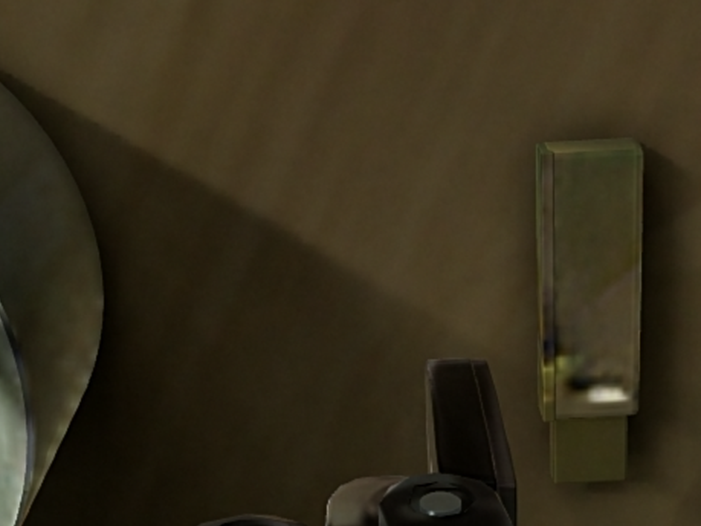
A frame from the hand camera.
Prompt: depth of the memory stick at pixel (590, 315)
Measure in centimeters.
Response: The z-distance from the camera to the memory stick at pixel (590, 315) is 20.3 cm.

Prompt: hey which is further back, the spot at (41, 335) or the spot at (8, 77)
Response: Of the pair the spot at (41, 335) and the spot at (8, 77), the one farther out is the spot at (8, 77).

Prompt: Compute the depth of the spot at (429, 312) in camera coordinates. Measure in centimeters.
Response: Measured from the camera, the spot at (429, 312) is 21.1 cm away.

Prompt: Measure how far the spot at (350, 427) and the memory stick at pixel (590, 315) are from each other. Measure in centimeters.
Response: The distance from the spot at (350, 427) to the memory stick at pixel (590, 315) is 4.4 cm.

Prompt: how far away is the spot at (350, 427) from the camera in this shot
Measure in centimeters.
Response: In camera coordinates, the spot at (350, 427) has a depth of 21.7 cm.

